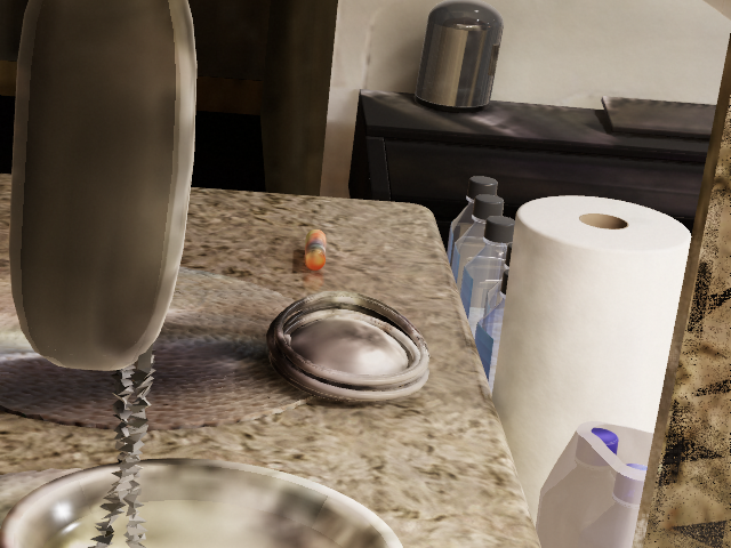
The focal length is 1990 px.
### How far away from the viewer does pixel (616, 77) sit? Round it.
339 centimetres

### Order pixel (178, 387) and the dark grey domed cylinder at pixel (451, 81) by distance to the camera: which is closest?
Pixel (178, 387)

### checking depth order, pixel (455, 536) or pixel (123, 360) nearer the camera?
Pixel (123, 360)

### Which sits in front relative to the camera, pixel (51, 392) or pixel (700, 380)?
Pixel (700, 380)

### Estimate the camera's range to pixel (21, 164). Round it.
93 centimetres

